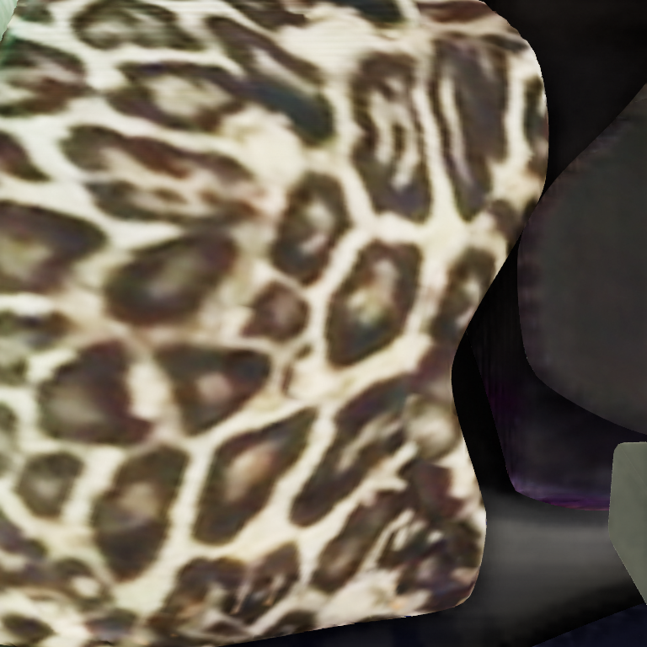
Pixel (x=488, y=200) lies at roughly 127 mm from the camera.
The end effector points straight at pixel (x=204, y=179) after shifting 25 mm left and 52 mm up.
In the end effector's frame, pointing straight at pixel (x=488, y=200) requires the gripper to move up.
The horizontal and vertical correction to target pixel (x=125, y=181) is 44 mm left and 52 mm up.
